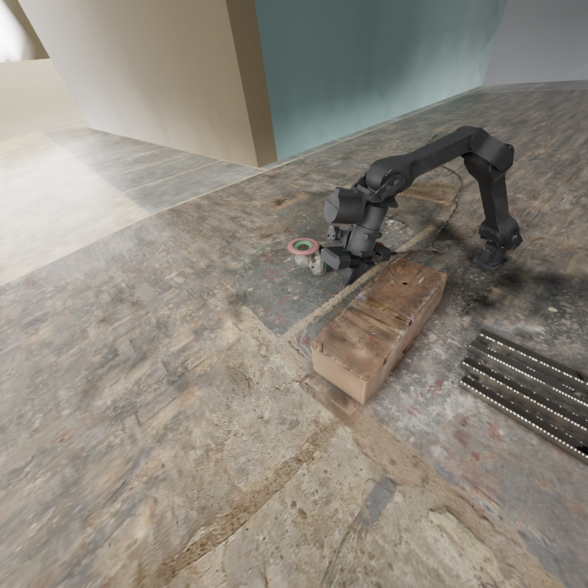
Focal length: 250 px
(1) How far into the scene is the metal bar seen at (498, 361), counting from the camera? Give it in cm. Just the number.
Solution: 53.8
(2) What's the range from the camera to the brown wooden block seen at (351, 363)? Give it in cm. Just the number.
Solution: 48.6
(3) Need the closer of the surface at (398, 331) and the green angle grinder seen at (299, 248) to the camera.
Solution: surface at (398, 331)
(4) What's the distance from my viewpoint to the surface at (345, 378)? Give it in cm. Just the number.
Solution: 51.1
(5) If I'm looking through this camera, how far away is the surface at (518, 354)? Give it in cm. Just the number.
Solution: 54.8
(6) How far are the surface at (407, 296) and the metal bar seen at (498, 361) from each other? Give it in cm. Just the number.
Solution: 22.5
